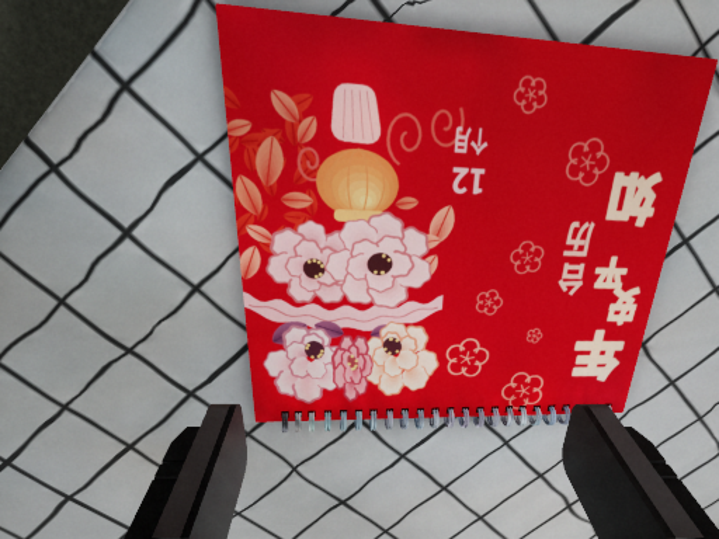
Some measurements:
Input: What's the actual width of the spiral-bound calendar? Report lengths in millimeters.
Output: My estimate is 204 mm.
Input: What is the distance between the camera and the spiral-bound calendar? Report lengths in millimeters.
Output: I'd estimate 216 mm.
